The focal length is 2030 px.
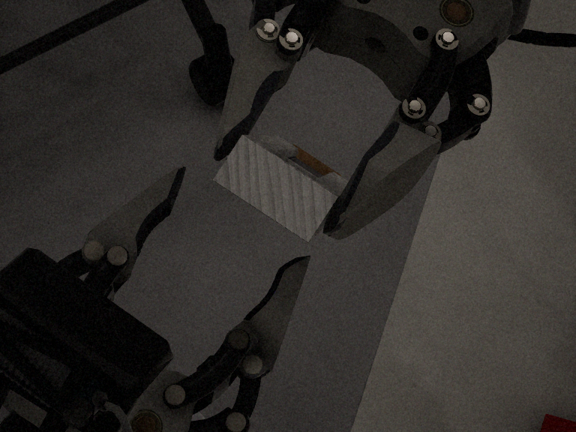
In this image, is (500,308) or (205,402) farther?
(500,308)

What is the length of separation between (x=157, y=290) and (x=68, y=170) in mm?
194

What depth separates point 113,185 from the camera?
203.2cm

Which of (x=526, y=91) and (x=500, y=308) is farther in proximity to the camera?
(x=526, y=91)

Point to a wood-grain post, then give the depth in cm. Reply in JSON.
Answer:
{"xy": [316, 190], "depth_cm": 74.2}

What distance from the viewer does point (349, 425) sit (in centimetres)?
180.2

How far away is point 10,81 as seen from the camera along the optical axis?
215.1cm

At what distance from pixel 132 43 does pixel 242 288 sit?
14.68 inches

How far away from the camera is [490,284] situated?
43.25 inches

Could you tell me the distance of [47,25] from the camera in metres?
2.204

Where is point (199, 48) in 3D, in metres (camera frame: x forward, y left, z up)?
(2.152, 0.094, 0.177)

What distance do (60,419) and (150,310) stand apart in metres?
1.195

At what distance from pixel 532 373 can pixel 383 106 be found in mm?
1026

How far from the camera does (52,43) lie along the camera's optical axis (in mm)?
1971

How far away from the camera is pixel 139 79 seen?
83.90 inches

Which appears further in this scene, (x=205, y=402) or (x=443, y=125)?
(x=205, y=402)

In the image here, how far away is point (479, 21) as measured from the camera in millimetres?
774

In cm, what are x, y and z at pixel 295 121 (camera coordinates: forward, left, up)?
(206.3, -0.8, 9.5)
